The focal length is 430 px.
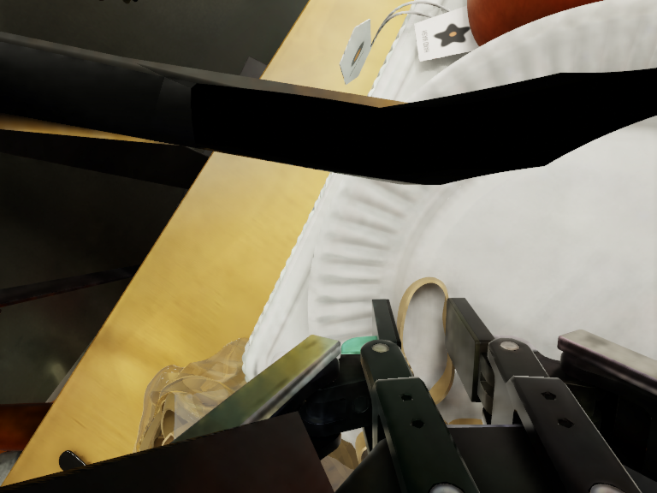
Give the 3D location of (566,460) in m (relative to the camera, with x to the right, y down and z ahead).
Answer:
(0.042, 0.038, 0.075)

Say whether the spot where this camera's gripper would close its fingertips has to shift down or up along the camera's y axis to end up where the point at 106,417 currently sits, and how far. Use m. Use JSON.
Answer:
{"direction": "down", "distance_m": 0.118}

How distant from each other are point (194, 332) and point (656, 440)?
1.069 feet

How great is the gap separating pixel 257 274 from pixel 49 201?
1.006 m

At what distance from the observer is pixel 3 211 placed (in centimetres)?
110.8

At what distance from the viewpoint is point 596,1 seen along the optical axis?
5.06 inches

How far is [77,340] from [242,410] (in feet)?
4.049

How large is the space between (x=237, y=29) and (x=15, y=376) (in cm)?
107.4

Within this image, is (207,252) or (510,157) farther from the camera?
(207,252)

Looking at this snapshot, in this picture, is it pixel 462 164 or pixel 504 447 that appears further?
pixel 504 447

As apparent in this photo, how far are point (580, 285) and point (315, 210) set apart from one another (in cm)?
11.3

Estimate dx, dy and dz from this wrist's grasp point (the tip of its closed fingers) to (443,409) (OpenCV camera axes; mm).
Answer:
(16, 43, 22)

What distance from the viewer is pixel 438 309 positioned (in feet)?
0.595

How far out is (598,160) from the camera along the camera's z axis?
0.505 ft

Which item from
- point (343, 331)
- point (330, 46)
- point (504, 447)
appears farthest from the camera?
point (330, 46)

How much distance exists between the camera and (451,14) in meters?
0.177

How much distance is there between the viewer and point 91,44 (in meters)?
1.072

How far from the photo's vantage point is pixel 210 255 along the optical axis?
35.8 centimetres

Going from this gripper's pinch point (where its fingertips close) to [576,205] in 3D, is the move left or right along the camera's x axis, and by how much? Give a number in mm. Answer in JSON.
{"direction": "right", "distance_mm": 57}

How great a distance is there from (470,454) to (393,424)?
0.055ft

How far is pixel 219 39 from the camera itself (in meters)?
1.061

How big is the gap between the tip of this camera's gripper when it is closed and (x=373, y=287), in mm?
23

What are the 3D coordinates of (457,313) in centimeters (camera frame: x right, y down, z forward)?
(4.6, 2.4, 15.1)

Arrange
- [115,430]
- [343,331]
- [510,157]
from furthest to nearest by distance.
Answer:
[115,430] > [343,331] > [510,157]

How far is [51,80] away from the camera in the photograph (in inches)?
0.62

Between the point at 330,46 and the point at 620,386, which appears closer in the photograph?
the point at 620,386

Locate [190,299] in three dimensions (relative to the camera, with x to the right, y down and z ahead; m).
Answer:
(-0.117, 0.045, 0.361)
